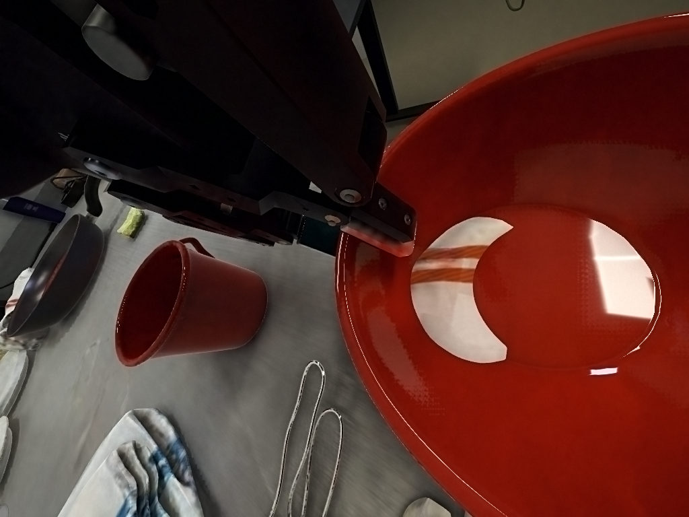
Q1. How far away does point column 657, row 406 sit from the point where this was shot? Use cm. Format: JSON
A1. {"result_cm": 7.0}

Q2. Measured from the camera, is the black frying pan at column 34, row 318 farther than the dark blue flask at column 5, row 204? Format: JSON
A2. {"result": false}

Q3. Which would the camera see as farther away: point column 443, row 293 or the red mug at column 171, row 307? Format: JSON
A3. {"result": "red mug at column 171, row 307"}

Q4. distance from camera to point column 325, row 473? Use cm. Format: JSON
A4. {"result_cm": 13.3}

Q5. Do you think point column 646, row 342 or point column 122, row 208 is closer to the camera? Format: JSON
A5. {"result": "point column 646, row 342"}

